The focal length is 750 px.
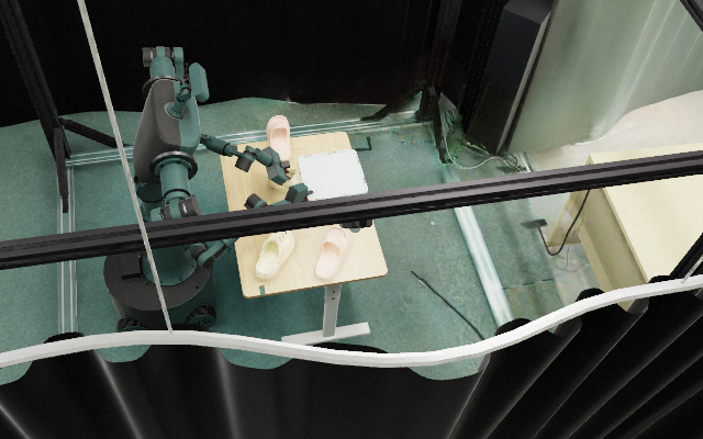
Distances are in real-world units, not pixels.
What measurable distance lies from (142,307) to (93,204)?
902mm

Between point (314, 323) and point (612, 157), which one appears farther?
point (314, 323)

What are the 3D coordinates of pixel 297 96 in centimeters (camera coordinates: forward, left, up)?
(446.9, 32.3, 73.3)

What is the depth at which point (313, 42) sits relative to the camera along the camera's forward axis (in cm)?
418.4

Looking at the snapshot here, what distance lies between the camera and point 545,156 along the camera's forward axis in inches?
174.01

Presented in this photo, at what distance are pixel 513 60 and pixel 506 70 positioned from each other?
79 mm

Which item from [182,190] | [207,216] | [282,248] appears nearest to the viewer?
[207,216]

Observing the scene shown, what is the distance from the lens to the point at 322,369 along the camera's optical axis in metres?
1.36

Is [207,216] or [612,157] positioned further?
[612,157]

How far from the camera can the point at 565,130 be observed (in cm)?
436.0

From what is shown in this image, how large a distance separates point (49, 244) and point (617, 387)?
1.29 metres

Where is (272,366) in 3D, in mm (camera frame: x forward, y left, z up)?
(3533, 368, -688)

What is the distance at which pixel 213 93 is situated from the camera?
4378 mm

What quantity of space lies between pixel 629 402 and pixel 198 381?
1.18 metres

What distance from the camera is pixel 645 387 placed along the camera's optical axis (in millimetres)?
1916

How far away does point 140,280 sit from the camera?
3.44 metres

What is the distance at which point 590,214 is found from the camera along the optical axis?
11.670ft
